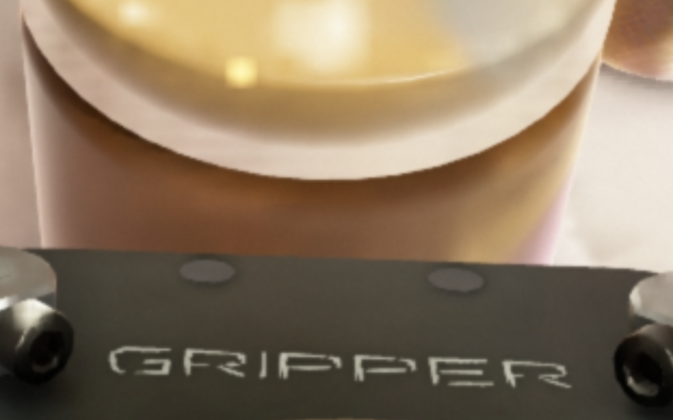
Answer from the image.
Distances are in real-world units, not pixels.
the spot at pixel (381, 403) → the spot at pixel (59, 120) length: 102 mm
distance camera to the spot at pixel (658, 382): 124 mm
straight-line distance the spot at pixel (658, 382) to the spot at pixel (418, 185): 84 mm
